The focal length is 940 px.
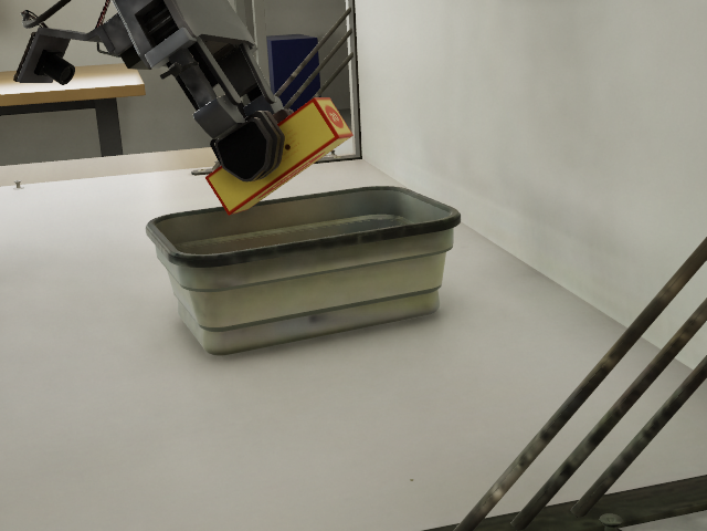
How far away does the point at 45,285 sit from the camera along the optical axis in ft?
2.144

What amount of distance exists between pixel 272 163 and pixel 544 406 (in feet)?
0.646

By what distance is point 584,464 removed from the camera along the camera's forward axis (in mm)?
383

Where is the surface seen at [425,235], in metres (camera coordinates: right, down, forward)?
(0.041, -0.017, 0.530)

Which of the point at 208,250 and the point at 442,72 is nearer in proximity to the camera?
the point at 208,250

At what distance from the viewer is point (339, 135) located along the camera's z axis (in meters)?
0.516

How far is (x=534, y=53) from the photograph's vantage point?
1.957 ft

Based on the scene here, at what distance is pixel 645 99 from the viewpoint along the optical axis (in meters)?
0.478

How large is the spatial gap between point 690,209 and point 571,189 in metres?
0.123

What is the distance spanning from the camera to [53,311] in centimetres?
60.0

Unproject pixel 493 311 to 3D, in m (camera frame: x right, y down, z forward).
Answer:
(0.083, 0.027, 0.561)

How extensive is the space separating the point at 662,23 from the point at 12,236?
1.838ft

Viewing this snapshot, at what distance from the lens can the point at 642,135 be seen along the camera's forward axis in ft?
1.591

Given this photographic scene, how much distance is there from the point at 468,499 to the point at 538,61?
32.5cm

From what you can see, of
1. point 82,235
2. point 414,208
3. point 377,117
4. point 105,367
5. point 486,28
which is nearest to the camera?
point 105,367

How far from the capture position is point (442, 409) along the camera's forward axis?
1.435 ft

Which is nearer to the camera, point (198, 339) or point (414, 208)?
point (198, 339)
